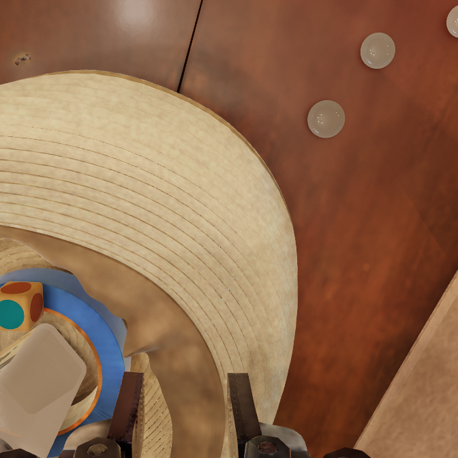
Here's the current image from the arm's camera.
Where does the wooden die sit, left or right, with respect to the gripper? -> Left.
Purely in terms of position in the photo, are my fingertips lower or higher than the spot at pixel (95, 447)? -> Higher.
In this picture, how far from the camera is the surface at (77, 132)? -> 20.4 cm.
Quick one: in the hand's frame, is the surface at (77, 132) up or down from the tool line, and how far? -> 8.6 cm up.
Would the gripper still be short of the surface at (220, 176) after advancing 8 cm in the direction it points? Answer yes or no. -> No.
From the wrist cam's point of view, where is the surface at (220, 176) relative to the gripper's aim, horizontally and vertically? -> 1.4 cm to the right, then 6.6 cm up.
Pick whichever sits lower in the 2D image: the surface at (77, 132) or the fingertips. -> The fingertips.
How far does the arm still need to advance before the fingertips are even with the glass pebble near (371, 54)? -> 14.0 cm.
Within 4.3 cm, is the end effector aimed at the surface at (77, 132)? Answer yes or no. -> No.
